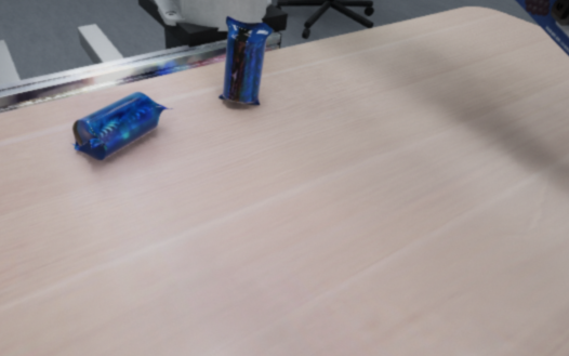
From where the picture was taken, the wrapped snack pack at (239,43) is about 422 mm away.
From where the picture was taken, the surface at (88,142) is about 361 mm away.
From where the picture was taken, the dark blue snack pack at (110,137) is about 363 mm away.
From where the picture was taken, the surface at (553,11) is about 394 mm away.
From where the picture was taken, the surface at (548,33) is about 415 mm away.
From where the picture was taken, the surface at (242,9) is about 575 mm away.
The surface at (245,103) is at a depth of 473 mm.
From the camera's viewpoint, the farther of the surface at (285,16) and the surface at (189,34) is the surface at (285,16).
